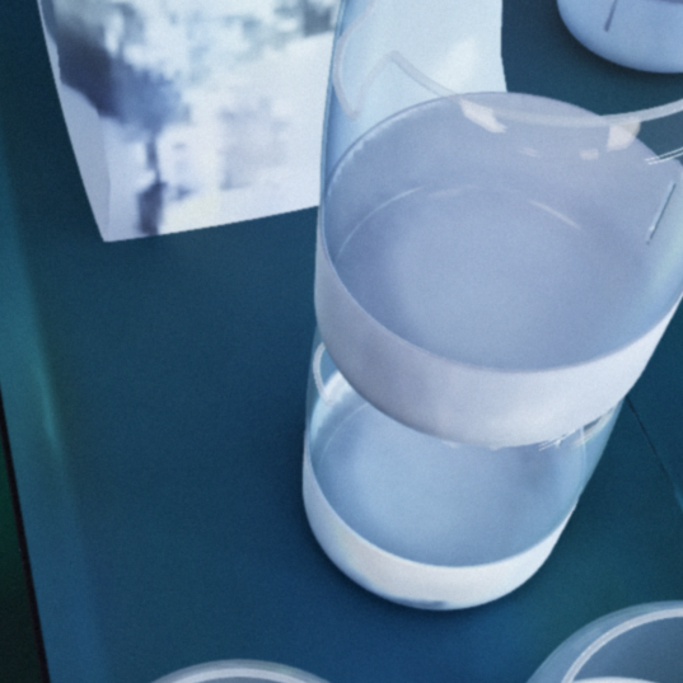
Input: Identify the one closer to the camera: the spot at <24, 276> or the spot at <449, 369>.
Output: the spot at <449, 369>
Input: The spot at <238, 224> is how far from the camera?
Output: 91.9 centimeters
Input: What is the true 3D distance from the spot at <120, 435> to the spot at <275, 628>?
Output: 18.7 centimeters
